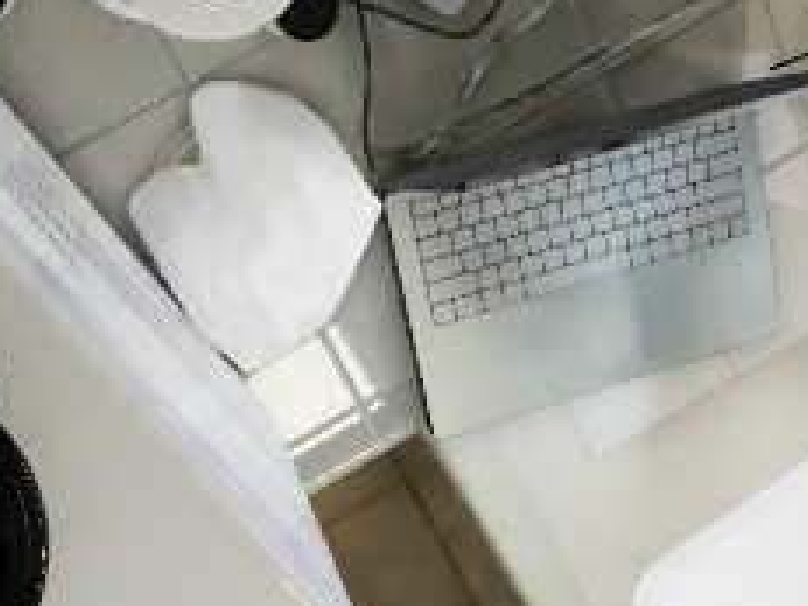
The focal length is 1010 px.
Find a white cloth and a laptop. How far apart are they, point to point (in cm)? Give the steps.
White cloth: pixel (288, 218), depth ≈ 73.4 cm
Laptop: pixel (557, 250), depth ≈ 82.5 cm
Offset across the image ≈ 22.3 cm
Depth offset = 82.5 − 73.4 = 9.1 cm
Total distance = √(offset across the image² + depth offset²) = √(22.3² + 9.1²) = 24.1 cm
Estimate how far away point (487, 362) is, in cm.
83.2
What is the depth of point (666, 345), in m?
0.862
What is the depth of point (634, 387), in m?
0.886
